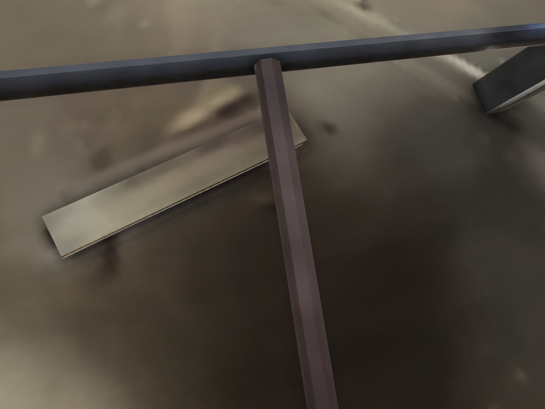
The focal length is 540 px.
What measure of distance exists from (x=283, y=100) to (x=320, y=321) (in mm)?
62

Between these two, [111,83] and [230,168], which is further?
[230,168]

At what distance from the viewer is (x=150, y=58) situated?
159mm

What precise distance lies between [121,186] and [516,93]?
0.612 ft

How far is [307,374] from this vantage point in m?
0.135

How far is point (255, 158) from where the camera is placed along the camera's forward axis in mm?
235

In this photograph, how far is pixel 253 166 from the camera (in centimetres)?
23.4

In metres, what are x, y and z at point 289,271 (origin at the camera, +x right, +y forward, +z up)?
(0.004, 0.142, -0.018)

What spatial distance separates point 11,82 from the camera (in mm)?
147

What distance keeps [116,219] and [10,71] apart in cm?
7.8

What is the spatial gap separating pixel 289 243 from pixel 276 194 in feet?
0.048

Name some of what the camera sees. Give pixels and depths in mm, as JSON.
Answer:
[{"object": "flat strip", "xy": [170, 181], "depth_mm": 223}]

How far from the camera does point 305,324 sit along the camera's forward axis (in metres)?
0.137

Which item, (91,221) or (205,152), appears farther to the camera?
(205,152)

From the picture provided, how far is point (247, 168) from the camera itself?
232 millimetres

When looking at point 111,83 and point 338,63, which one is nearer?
point 111,83

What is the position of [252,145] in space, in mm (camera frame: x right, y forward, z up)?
(-9, 237, 26)

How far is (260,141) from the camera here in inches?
9.38
